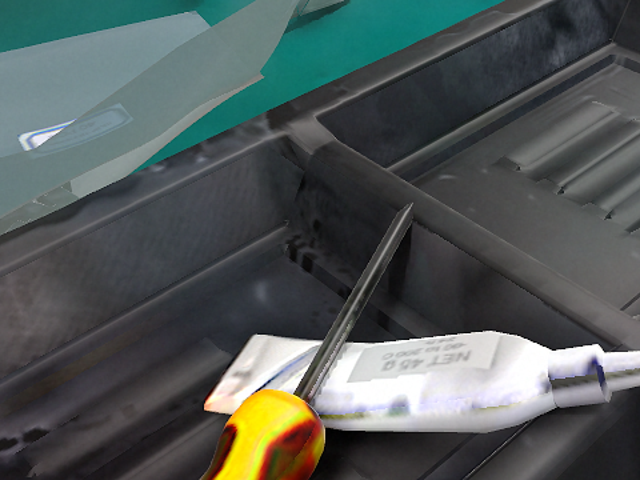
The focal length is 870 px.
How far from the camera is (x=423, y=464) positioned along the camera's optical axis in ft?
0.89

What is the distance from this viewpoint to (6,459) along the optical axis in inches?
10.66

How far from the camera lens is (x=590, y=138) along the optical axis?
0.41 meters

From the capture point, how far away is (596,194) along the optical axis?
37.5 centimetres

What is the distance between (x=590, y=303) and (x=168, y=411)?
140 mm

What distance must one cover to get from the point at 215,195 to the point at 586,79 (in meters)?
0.22

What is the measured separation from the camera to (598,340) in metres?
0.27

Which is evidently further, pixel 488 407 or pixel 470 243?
pixel 470 243

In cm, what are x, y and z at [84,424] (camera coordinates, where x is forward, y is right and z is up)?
(27.8, -7.5, -5.9)

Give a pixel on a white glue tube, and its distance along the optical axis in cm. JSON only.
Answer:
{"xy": [514, 390], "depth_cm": 23.7}

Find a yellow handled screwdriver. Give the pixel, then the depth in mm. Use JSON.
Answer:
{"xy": [283, 450], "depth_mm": 237}

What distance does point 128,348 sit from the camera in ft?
1.00

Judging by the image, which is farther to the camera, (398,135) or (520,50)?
(520,50)

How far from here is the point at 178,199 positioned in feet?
1.04

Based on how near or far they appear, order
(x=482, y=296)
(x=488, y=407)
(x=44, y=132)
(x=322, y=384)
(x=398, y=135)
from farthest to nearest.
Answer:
1. (x=44, y=132)
2. (x=398, y=135)
3. (x=482, y=296)
4. (x=322, y=384)
5. (x=488, y=407)

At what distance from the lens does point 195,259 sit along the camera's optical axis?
32.8 cm

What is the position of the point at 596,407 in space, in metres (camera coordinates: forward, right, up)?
(0.245, 0.078, -0.047)

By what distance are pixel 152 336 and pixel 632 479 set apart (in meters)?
0.17

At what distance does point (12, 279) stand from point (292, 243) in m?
0.11
